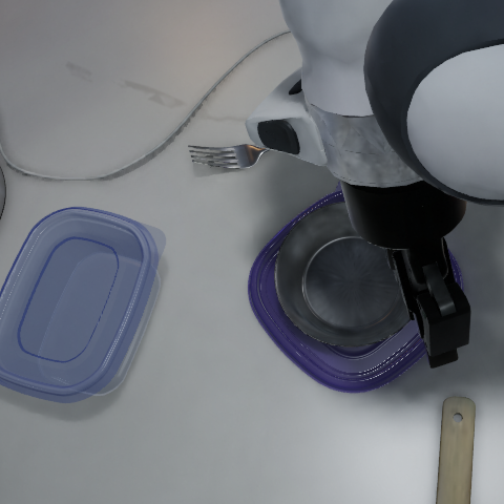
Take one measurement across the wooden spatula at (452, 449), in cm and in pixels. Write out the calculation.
True size: about 2.7 cm
Edges: (440, 449), (473, 451)
Apparent size = sqrt((473 - 440)^2 + (451 - 449)^2) = 33 px
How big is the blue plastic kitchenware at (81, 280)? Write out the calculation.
True size: about 15.9 cm
Edges: (30, 395), (112, 212)
Apparent size = sqrt((112 - 30)^2 + (395 - 212)^2) = 201 px
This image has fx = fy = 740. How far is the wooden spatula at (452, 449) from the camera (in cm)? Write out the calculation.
Distance from the camera = focal length * true size / apparent size = 740 * 2.7 / 33 = 60.5 cm
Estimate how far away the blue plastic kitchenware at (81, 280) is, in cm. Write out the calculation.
Distance from the camera = focal length * true size / apparent size = 740 * 15.9 / 201 = 58.5 cm
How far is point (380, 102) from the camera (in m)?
0.27
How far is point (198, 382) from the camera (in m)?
0.64
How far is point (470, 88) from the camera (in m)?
0.24
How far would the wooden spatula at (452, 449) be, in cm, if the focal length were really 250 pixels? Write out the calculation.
Distance from the camera = focal length * true size / apparent size = 250 * 2.7 / 33 = 20.5 cm
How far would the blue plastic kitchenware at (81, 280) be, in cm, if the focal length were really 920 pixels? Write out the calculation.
Distance from the camera = focal length * true size / apparent size = 920 * 15.9 / 201 = 72.8 cm
